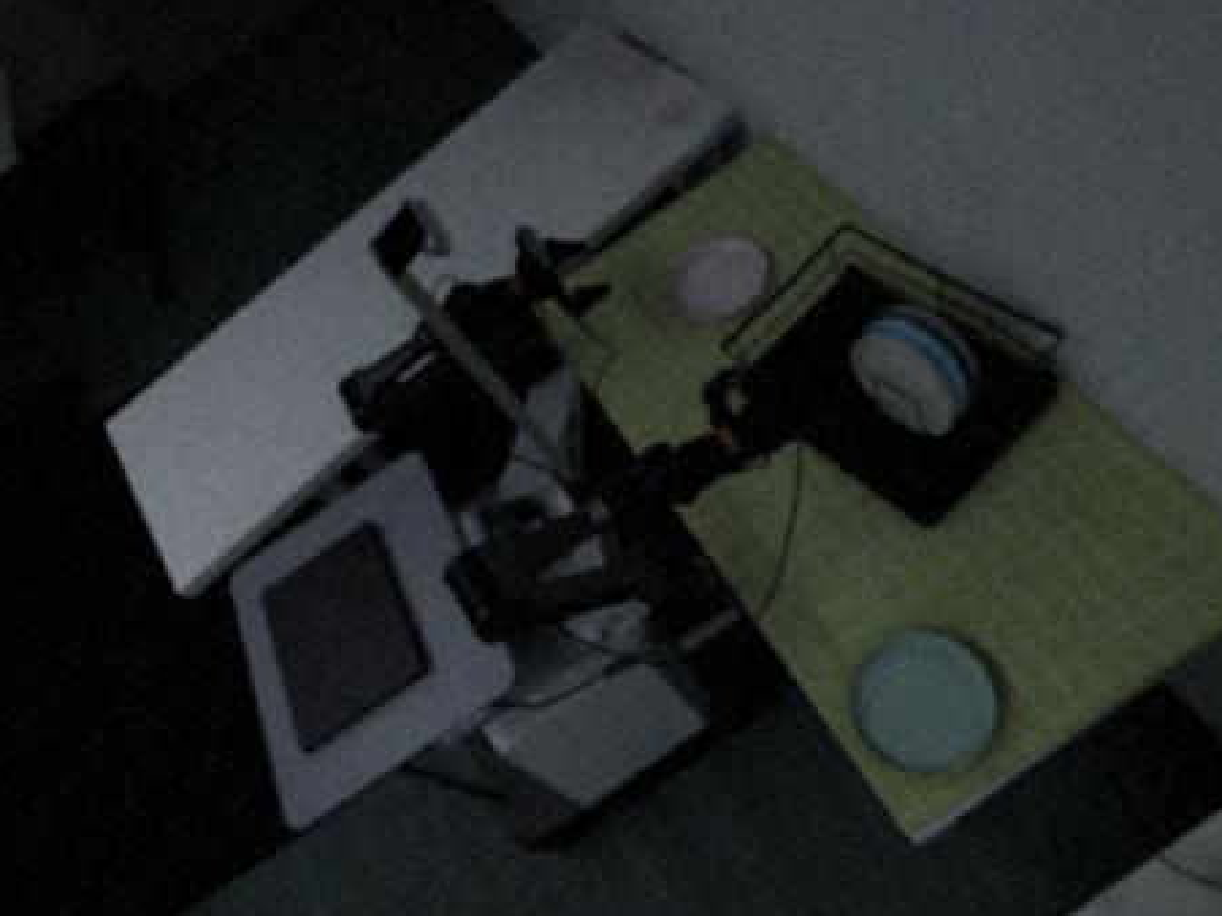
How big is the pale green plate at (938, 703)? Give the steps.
Physical span ≈ 18.3 cm
Opposite edges: (848, 703), (994, 703)
Span in the image = 994 − 848 = 146 px
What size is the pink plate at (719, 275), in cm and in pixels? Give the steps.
Physical span ≈ 17.6 cm
Opposite edges: (671, 279), (763, 279)
Span in the image = 763 − 671 = 92 px
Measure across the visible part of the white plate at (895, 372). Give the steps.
Physical span ≈ 18.3 cm
Opposite edges: (858, 338), (948, 427)
Span in the image = √((948 − 858)² + (427 − 338)²) = 127 px
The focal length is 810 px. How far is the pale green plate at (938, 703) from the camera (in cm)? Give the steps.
Distance = focal length × physical span ÷ span in the image = 810 × 18.3 ÷ 146 = 101.5 cm
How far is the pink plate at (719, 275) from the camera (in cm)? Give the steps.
Distance = focal length × physical span ÷ span in the image = 810 × 17.6 ÷ 92 = 155.0 cm
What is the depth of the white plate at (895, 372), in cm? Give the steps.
Distance = focal length × physical span ÷ span in the image = 810 × 18.3 ÷ 127 = 116.7 cm
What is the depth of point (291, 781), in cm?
123.7
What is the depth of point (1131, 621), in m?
1.03
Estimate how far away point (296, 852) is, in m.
2.10
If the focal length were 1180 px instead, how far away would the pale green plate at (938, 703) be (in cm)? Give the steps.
Distance = focal length × physical span ÷ span in the image = 1180 × 18.3 ÷ 146 = 147.9 cm
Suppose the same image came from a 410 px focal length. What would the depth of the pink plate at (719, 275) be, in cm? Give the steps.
Distance = focal length × physical span ÷ span in the image = 410 × 17.6 ÷ 92 = 78.4 cm
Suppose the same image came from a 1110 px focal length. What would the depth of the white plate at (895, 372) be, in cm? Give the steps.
Distance = focal length × physical span ÷ span in the image = 1110 × 18.3 ÷ 127 = 159.9 cm
